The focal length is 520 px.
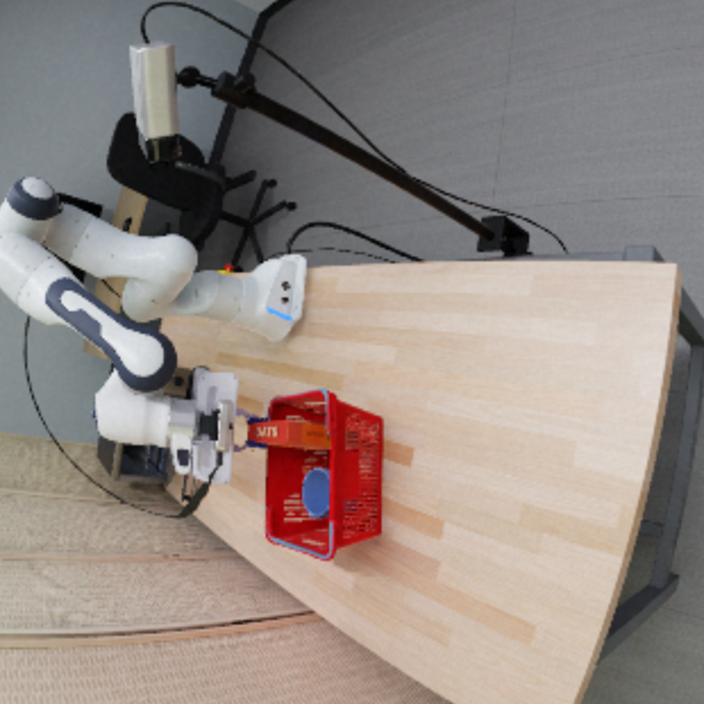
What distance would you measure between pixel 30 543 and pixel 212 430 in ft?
2.179

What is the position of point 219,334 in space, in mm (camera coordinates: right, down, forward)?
(-411, -54, 1568)

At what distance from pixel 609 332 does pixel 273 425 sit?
22.14 inches

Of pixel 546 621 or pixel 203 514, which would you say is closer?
pixel 546 621

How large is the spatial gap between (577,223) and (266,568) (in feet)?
4.620

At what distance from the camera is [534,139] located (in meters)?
1.747

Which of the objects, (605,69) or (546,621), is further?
(605,69)

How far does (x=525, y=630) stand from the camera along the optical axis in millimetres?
673

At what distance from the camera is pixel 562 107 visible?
1673 millimetres

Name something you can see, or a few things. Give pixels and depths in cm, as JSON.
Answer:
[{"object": "red basket", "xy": [341, 464], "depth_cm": 87.0}]

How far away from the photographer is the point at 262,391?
1321 mm

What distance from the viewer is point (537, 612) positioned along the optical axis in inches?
26.27

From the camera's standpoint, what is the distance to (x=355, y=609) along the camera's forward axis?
0.939 metres

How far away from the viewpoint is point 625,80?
1.482 meters

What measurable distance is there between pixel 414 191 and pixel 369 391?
0.443 metres

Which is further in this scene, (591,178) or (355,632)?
(591,178)

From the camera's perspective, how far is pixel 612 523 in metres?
0.618

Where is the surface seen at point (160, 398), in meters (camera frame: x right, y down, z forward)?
(-0.332, 0.078, 0.850)
